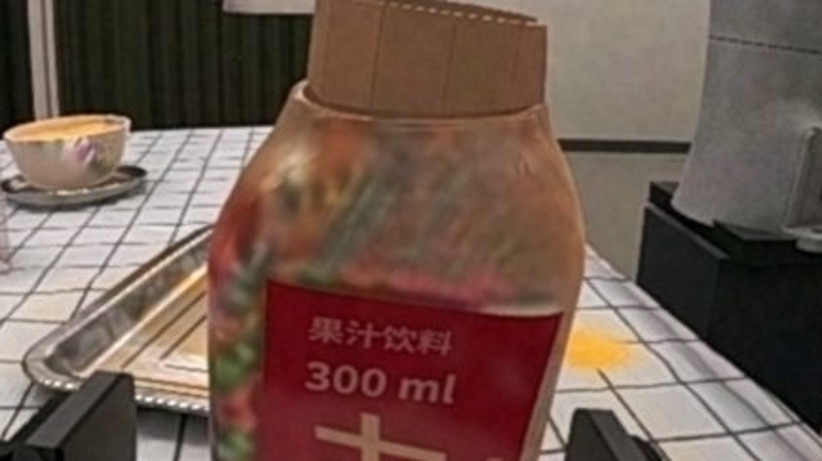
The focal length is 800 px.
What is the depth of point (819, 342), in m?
0.577
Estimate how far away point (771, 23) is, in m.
0.507
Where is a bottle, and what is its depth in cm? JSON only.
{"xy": [426, 207], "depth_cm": 10.6}
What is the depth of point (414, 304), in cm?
11.2
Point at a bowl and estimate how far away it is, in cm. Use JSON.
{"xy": [35, 164], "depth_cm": 63.7}
